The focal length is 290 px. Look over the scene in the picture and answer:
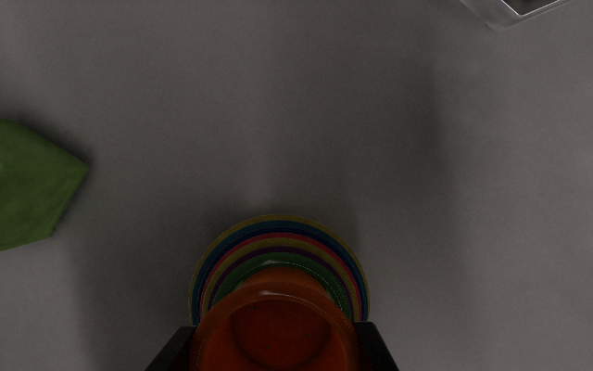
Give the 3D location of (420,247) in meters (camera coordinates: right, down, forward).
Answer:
(0.078, 0.039, 0.181)

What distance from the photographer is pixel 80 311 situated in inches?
7.22

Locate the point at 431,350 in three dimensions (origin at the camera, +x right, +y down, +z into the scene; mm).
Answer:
(86, 105, 184)

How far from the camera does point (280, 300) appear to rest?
11.0 cm

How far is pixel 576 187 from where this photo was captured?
7.06 inches

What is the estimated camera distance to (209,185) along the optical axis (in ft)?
0.589

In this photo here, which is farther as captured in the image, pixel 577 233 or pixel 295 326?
pixel 577 233

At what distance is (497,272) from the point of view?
0.597ft

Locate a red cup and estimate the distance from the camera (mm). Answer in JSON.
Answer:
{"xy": [244, 242], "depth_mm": 121}

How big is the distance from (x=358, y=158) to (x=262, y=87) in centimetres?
7.3

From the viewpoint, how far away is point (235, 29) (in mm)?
175

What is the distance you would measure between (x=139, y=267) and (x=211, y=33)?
152 mm

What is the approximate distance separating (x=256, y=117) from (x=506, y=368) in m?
0.226

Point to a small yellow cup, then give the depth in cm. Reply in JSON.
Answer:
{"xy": [219, 272], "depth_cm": 11.7}

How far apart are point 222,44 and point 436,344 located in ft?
0.759

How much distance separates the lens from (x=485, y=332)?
18.4 centimetres

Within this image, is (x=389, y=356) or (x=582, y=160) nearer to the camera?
(x=389, y=356)

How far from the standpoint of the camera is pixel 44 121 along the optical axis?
178 mm

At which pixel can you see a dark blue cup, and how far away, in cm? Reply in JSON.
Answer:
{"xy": [336, 249], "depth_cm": 12.5}

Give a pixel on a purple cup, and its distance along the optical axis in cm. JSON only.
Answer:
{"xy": [277, 248], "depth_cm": 11.3}

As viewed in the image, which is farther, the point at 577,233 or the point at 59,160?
the point at 577,233
